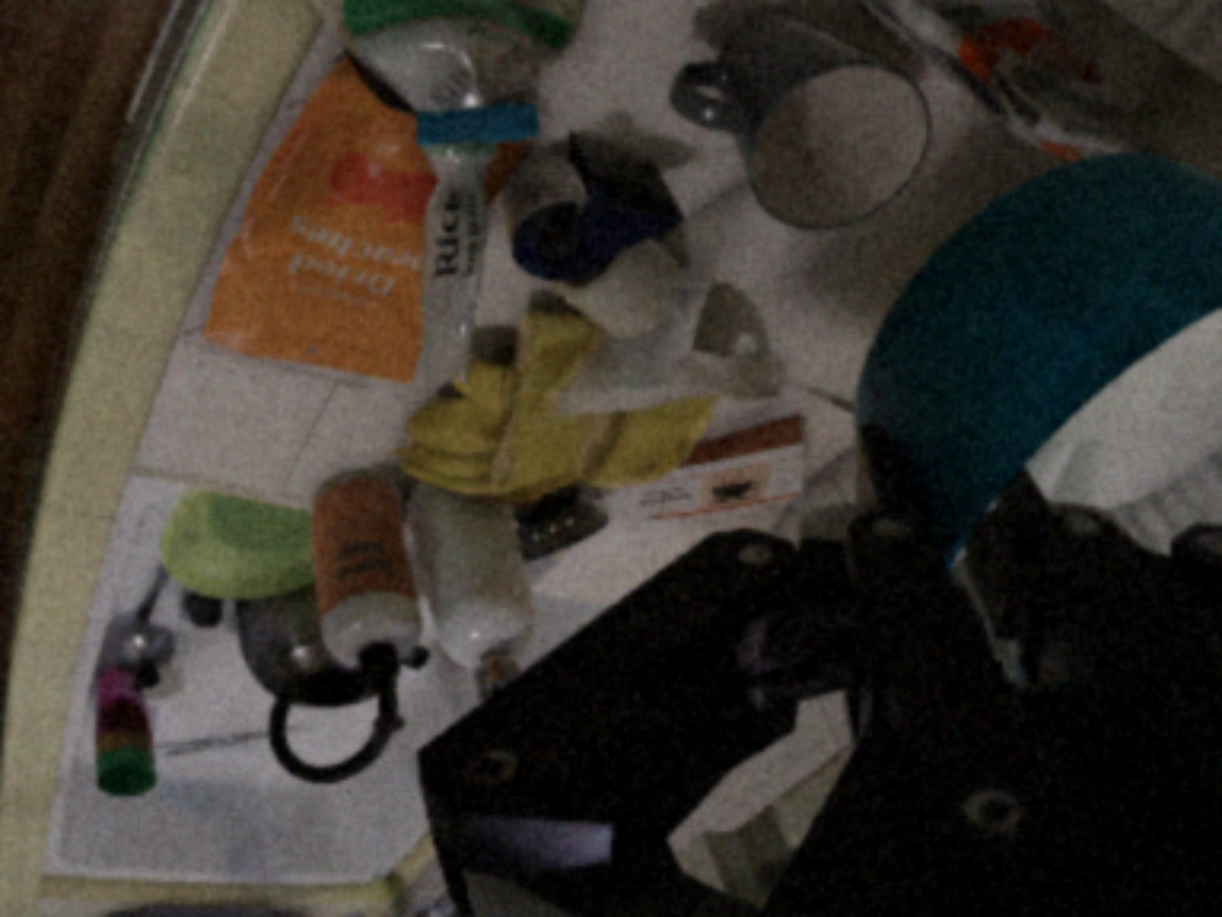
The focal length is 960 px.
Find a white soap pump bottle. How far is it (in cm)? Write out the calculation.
Position in the image: (482, 581)
Edges: (423, 581), (521, 557)
Size in pixels = √((521 − 423)² + (581 − 557)²) = 101 px
True size ≈ 6.8 cm
Depth = focal length × true size / size in pixels = 960 × 6.8 / 101 = 64.6 cm
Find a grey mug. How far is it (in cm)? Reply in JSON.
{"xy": [819, 160], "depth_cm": 49.8}
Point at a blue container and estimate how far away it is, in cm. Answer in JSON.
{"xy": [953, 342], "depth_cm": 14.6}
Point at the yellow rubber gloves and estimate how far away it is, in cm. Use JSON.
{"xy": [504, 463], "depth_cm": 59.8}
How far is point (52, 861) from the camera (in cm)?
89.0
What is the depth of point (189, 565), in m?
0.77
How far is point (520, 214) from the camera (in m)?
0.46
